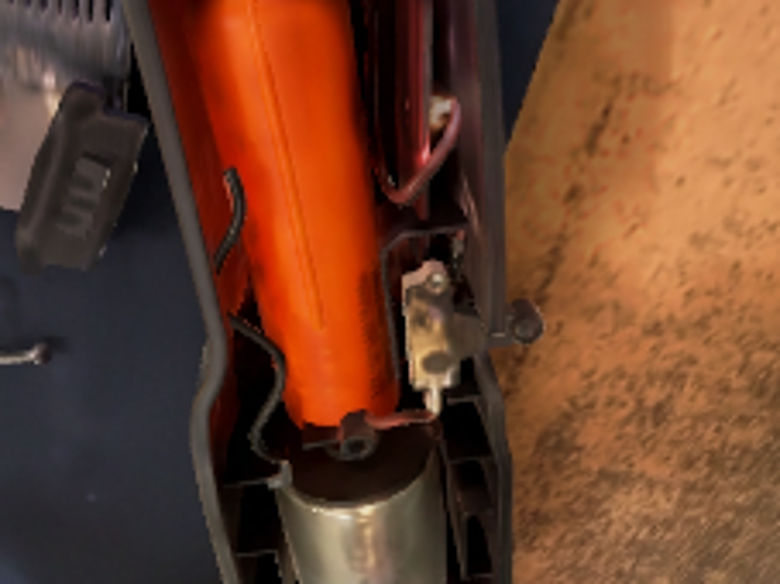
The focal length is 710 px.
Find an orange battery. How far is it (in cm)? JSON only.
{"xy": [269, 84], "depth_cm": 7.6}
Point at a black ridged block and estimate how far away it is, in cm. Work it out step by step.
Pixel: (104, 163)
Endpoints: (52, 263), (106, 101)
Size in pixels = √((106 - 52)² + (263 - 101)²) = 171 px
True size ≈ 2.5 cm
Distance = focal length × true size / size in pixels = 710 × 2.5 / 171 = 10.4 cm
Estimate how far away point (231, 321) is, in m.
0.090
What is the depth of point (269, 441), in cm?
11.5
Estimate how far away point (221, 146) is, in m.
0.085
